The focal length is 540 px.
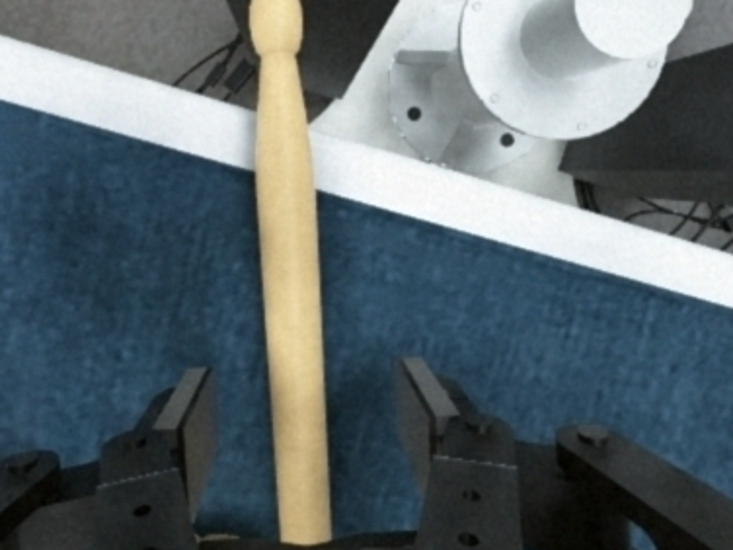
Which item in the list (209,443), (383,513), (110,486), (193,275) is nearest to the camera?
(110,486)

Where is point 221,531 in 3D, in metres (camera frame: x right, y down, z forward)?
(-0.047, 0.079, 0.176)

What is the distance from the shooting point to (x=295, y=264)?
0.479 ft

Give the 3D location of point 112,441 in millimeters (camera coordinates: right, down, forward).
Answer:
(-50, 32, 103)

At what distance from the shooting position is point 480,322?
0.569 feet

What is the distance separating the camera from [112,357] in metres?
0.161

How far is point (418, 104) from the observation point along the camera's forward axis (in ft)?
2.721

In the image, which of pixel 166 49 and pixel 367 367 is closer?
pixel 367 367

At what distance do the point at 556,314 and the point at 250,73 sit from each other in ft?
2.417

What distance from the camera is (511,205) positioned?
0.172 meters

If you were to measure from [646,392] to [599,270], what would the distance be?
41 millimetres

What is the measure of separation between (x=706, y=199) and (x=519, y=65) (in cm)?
36.5

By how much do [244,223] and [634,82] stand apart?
1.761 ft

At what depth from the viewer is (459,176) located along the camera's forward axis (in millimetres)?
171

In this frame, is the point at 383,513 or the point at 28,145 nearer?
the point at 28,145

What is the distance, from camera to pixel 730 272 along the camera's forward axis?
0.185 metres

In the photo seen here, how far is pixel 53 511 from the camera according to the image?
93 mm
